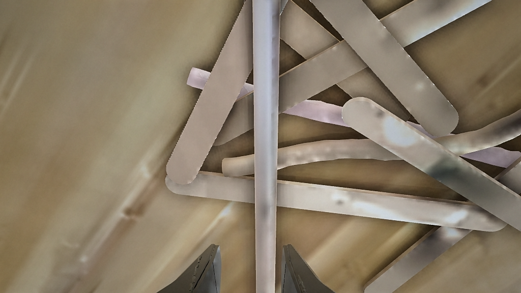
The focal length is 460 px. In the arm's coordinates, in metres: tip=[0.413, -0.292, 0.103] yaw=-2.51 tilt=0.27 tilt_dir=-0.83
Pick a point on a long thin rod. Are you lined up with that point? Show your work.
Long thin rod: pixel (263, 191)
Spot straight below the gripper: (254, 199)
Error right in the image ≈ 0.004 m
Error up in the image ≈ 0.013 m
Image right, in the arm's axes = (cos(yaw), sin(yaw)) = (cos(-2.51), sin(-2.51)) = (-0.807, -0.590)
Image up, in the arm's axes = (-sin(yaw), cos(yaw)) = (0.590, -0.807)
Move = error right × image right + error up × image up = 0.004 × (-0.807, -0.590) + 0.013 × (0.590, -0.807) = (0.004, -0.013) m
Goal = tip + move = (0.413, -0.292) + (0.004, -0.013) = (0.417, -0.305) m
Distance to move = √(0.004² + (-0.013)²) = 0.014 m
Lined up (within 0.02 m)? 0.014 < 0.02, so yes
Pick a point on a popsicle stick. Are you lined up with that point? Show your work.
Popsicle stick: pixel (212, 116)
Spot straight below the gripper: (254, 199)
Error right in the image ≈ -0.011 m
Error up in the image ≈ 0.037 m
Image right, in the arm's axes = (cos(yaw), sin(yaw)) = (cos(-2.51), sin(-2.51)) = (-0.807, -0.590)
Image up, in the arm's axes = (-sin(yaw), cos(yaw)) = (0.590, -0.807)
Move = error right × image right + error up × image up = -0.011 × (-0.807, -0.590) + 0.037 × (0.590, -0.807) = (0.031, -0.023) m
Goal = tip + move = (0.413, -0.292) + (0.031, -0.023) = (0.444, -0.315) m
Distance to move = √(0.031² + (-0.023)²) = 0.039 m
Lined up (within 0.02 m)? 0.039 ≥ 0.02, so no
